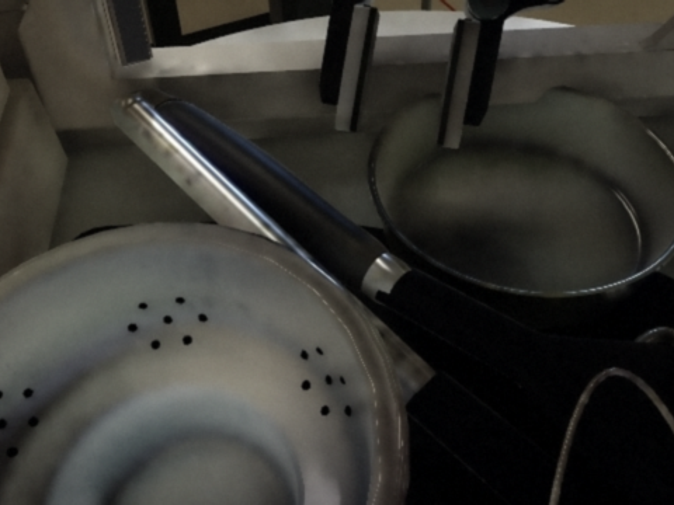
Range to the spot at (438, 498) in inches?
7.5 inches

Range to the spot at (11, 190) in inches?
8.9 inches

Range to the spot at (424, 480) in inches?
7.7 inches

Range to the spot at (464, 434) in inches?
7.0 inches

